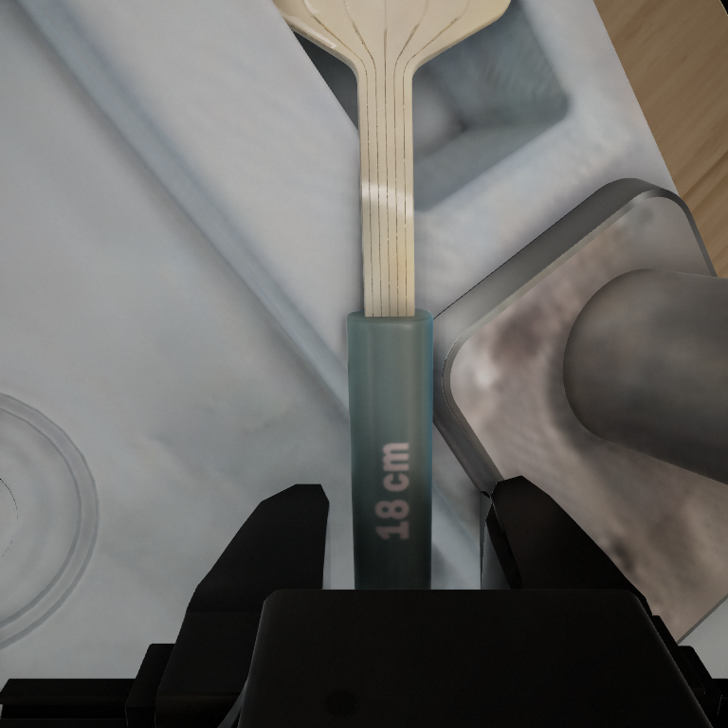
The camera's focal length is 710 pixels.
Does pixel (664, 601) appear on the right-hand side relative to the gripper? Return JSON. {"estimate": true}
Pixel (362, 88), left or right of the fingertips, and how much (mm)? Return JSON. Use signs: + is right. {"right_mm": -7}
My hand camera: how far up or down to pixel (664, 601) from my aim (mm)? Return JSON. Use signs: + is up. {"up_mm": -19}
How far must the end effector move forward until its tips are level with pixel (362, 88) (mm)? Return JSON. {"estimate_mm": 7}
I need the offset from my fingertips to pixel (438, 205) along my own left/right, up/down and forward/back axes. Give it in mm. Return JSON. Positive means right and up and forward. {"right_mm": 5, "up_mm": 58, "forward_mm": 10}
